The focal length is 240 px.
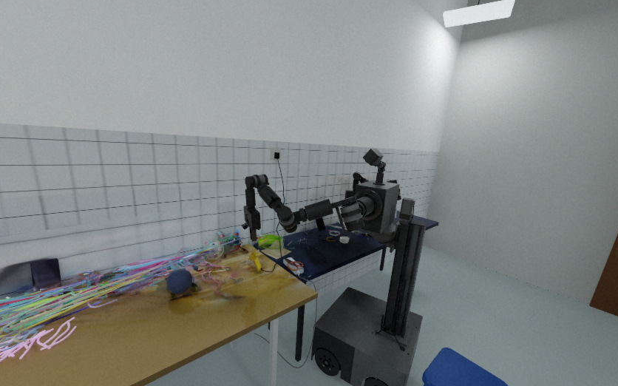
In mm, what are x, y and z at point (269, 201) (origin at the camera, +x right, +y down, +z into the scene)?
(-177, 47, 1093)

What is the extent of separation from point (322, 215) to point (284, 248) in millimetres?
626

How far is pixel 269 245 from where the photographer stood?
1.587 meters

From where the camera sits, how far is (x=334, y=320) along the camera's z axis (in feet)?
5.060

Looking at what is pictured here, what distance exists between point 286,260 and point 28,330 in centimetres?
101.1

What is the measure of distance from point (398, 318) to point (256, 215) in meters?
1.009

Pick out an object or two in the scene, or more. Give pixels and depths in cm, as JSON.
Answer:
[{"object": "dark flat square", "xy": [46, 268], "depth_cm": 101.9}]

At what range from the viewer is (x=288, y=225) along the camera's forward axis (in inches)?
42.70

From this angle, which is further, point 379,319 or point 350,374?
point 379,319

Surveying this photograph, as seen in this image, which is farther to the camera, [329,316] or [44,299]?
[329,316]

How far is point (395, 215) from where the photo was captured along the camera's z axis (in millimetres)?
2583

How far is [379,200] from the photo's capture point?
1239mm

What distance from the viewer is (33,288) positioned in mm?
983

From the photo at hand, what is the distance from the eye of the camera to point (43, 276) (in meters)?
1.008

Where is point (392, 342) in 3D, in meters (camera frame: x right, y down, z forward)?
(0.506, 0.907, 1.386)

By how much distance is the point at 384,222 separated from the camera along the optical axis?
4.336 feet

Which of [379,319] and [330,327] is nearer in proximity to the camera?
[330,327]

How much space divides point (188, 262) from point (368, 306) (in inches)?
49.47
